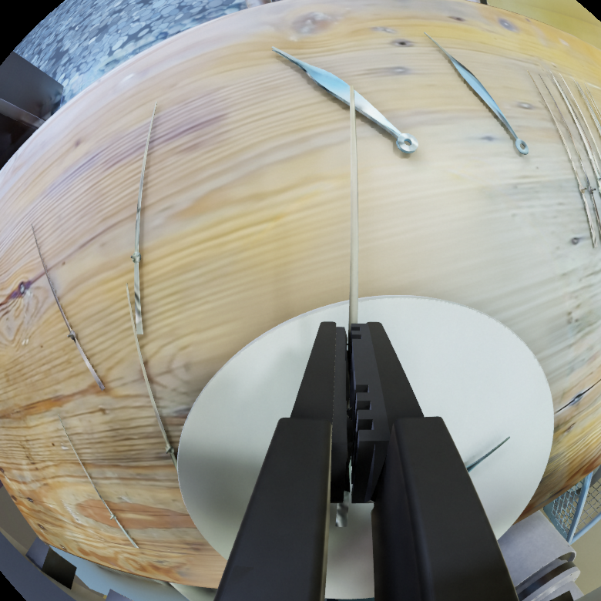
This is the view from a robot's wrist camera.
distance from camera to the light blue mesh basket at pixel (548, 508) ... 0.402 metres
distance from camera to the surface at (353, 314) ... 0.064 metres
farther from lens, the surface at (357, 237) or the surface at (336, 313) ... The surface at (336, 313)
